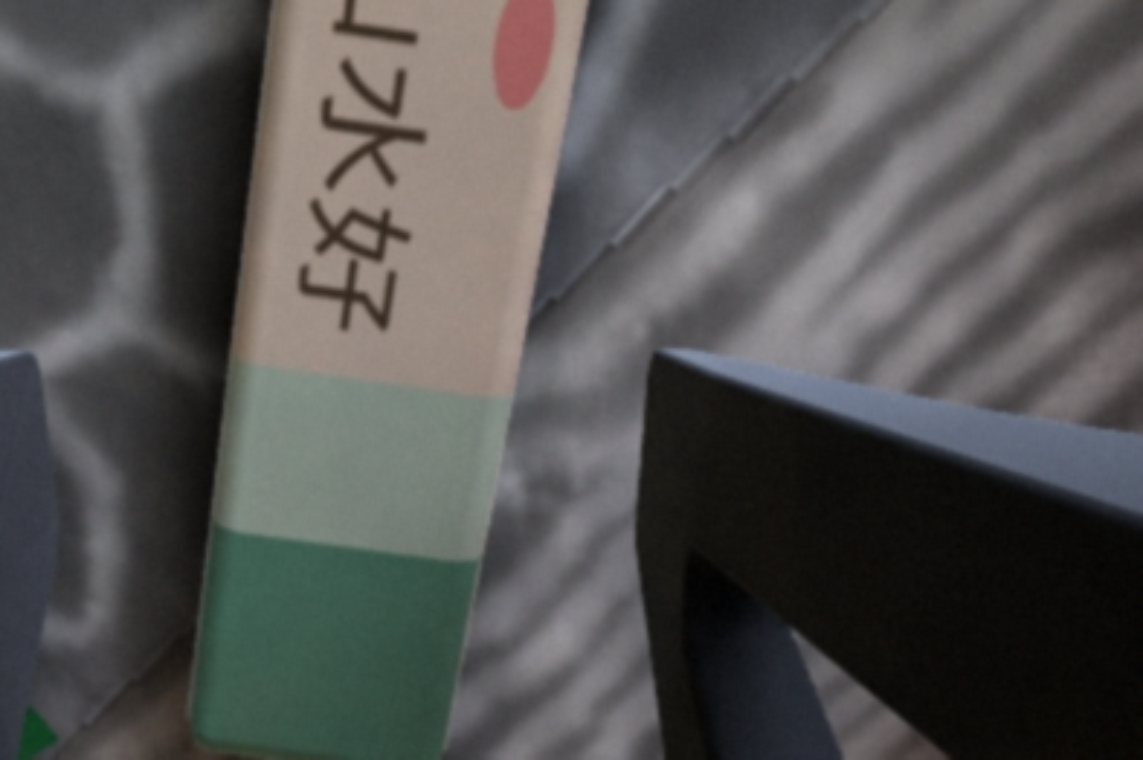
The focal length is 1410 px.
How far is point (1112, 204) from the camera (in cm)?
10.5
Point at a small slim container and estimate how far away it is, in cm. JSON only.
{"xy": [337, 355], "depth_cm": 9.7}
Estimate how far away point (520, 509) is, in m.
0.113
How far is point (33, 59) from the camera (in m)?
0.101
